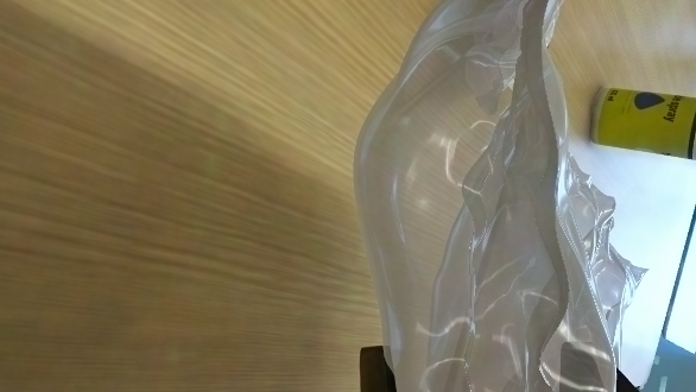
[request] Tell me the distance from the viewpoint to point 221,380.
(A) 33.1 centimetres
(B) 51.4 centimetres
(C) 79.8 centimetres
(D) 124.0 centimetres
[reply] (A) 33.1 centimetres
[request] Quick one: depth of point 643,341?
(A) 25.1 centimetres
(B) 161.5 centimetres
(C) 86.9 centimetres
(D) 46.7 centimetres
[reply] (B) 161.5 centimetres
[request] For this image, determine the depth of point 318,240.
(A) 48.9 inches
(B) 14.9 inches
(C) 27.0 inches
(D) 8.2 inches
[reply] (B) 14.9 inches
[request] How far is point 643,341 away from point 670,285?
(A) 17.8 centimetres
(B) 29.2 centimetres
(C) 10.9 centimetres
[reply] (B) 29.2 centimetres
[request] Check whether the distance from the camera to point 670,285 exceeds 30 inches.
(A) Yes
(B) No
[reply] (A) Yes
